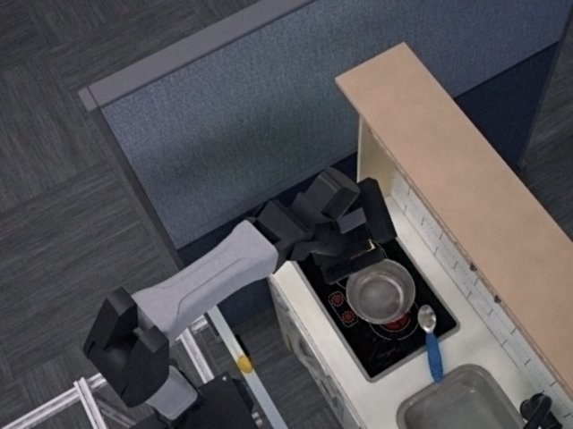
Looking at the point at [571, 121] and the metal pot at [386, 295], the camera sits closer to the metal pot at [386, 295].
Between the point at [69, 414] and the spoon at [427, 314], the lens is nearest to the spoon at [427, 314].
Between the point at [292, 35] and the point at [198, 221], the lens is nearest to the point at [292, 35].
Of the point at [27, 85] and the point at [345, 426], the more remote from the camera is the point at [27, 85].
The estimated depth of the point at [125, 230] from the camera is 2.1m.
